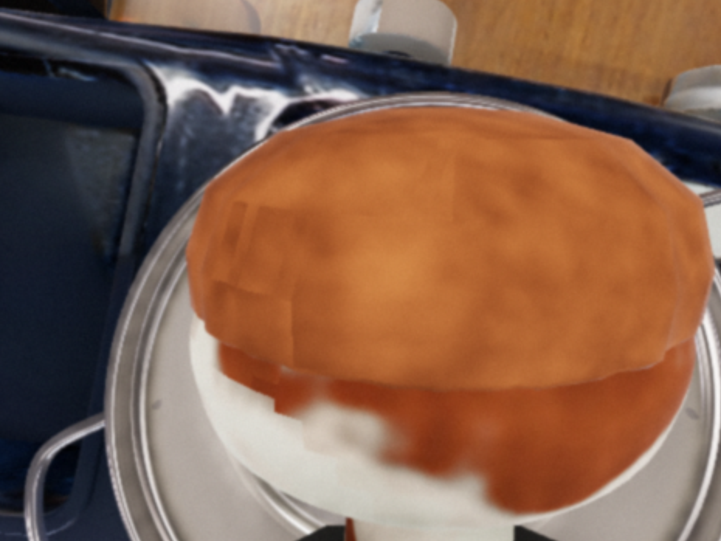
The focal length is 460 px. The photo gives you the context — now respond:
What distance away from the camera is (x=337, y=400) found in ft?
0.104

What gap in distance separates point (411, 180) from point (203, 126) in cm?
9.5

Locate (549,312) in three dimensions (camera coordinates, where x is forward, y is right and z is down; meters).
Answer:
(0.029, 0.012, 0.003)

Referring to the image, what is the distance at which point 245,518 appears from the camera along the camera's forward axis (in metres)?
0.092

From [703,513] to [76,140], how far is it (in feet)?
0.577

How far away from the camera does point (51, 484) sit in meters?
0.127

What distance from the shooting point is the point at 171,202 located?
11.2 centimetres

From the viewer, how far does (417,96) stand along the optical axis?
6.7 cm

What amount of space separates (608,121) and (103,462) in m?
0.147

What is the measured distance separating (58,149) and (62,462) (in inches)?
3.67

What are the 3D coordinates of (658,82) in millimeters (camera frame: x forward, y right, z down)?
(150, 100, -63)

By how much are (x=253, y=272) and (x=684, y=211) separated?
3.3 cm

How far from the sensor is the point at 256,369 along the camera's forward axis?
35 millimetres

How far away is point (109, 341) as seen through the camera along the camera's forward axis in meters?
0.112

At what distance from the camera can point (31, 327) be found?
144 millimetres

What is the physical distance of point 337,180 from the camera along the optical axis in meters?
0.032

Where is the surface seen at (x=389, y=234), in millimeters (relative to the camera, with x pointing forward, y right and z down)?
(29, 2, -2)

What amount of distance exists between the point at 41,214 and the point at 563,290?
159 millimetres
